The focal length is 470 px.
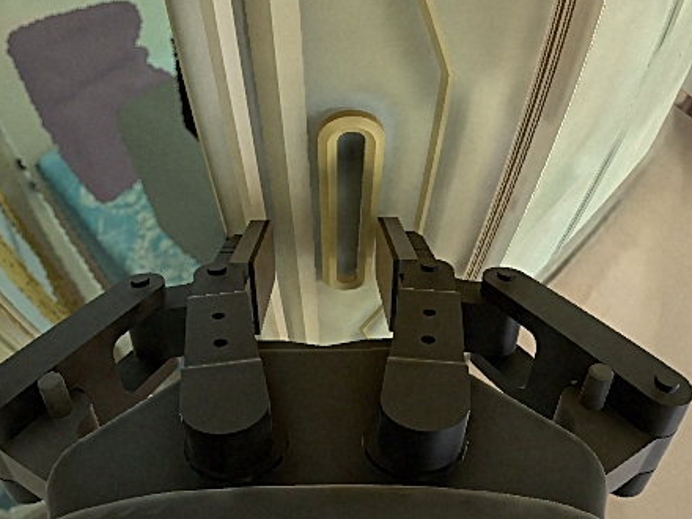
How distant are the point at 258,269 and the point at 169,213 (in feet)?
0.111

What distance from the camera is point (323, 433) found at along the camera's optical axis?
0.065 meters

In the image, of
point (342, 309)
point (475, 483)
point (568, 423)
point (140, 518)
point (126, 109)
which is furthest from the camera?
point (342, 309)

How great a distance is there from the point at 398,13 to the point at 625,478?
107 millimetres

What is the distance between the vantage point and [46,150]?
0.111 meters

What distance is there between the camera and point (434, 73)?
0.372ft

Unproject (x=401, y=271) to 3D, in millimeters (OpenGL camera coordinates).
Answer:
(15, -3, -122)

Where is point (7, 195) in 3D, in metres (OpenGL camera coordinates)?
(-0.111, 0.021, -0.127)

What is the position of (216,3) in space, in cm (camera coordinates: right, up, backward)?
(-2.8, 5.7, -9.2)

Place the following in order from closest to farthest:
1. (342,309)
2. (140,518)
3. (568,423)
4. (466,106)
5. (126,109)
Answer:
1. (140,518)
2. (568,423)
3. (126,109)
4. (466,106)
5. (342,309)

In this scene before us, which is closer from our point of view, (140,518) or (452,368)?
(140,518)

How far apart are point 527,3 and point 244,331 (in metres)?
0.097

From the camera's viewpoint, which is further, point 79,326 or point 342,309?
point 342,309

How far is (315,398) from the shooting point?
0.072 meters

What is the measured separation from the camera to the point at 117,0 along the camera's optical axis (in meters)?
0.078

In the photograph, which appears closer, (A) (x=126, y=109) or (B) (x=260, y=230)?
(A) (x=126, y=109)

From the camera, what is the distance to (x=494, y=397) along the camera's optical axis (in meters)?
0.072

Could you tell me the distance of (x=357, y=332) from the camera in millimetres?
230

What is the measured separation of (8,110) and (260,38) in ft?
0.232

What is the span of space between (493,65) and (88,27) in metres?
0.097

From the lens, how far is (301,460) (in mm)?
60

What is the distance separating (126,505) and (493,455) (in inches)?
1.97

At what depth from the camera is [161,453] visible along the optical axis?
60 millimetres
